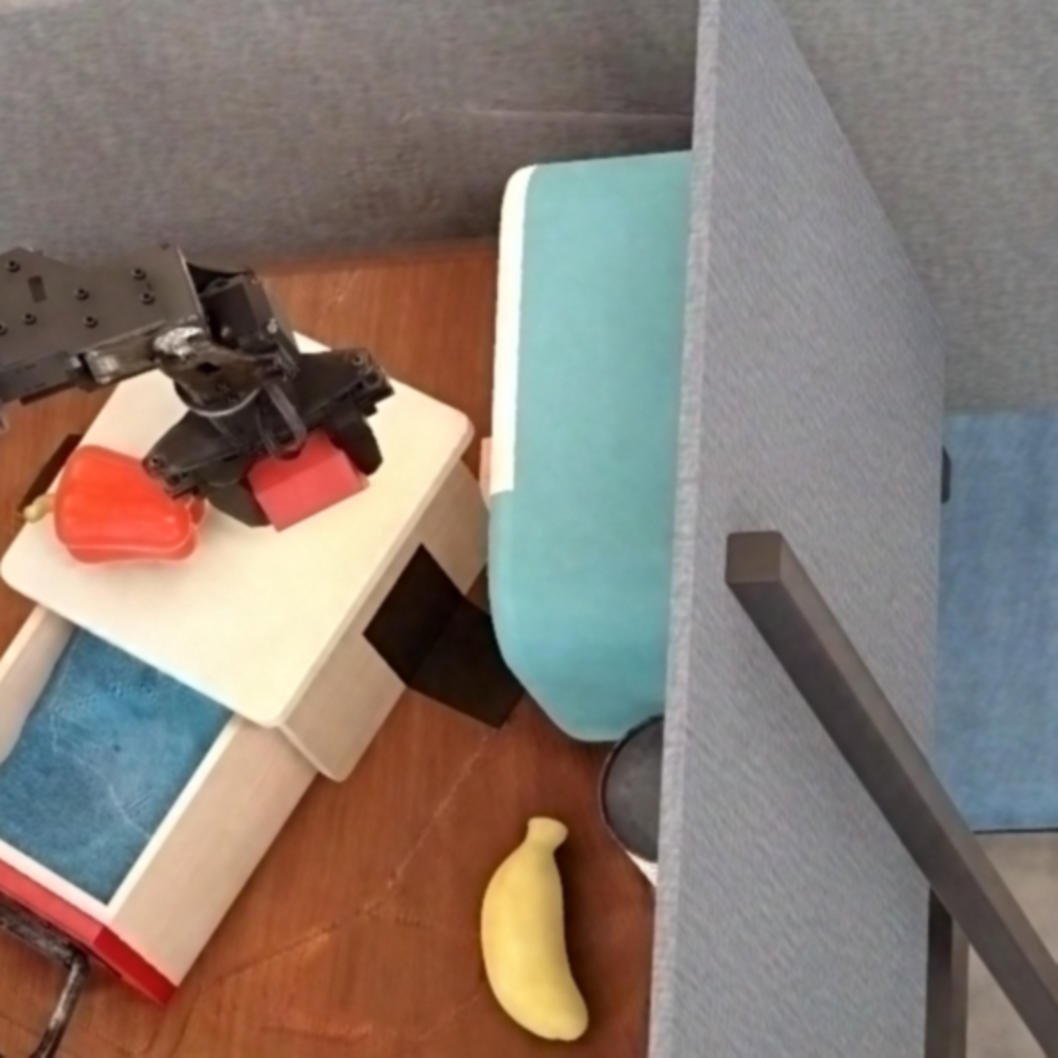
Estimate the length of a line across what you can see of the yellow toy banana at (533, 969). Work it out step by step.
Real span ≈ 8.0 cm
Endpoints: (520, 847), (541, 1036)
Apparent span = √((541 - 520)² + (1036 - 847)²) = 190 px
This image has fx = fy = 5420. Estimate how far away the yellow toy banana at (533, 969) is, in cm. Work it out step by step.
Distance from the camera = focal length × real span / apparent span = 5420 × 8.0 / 190 = 228.2 cm
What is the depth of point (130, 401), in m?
2.28
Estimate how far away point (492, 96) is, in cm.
235.7
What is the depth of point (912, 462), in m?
2.34
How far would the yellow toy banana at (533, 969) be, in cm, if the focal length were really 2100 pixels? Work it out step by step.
Distance from the camera = focal length × real span / apparent span = 2100 × 8.0 / 190 = 88.4 cm
